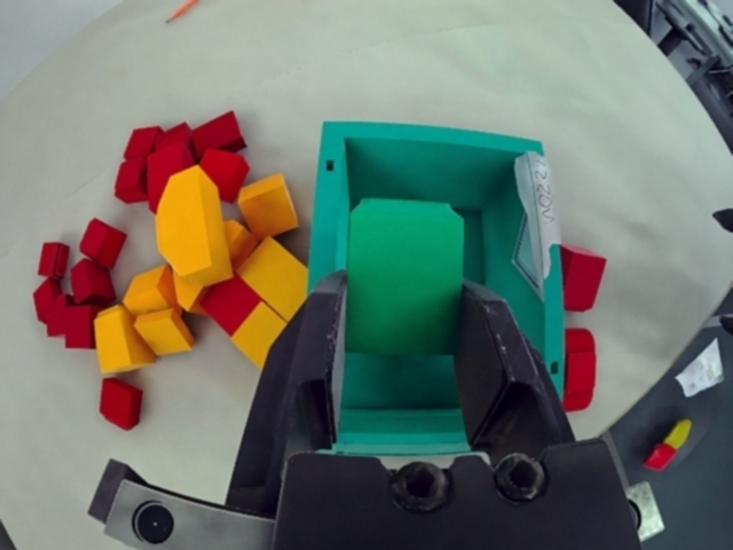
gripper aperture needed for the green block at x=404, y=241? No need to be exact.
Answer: 3 cm.
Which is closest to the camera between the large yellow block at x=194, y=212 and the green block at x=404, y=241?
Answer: The green block.
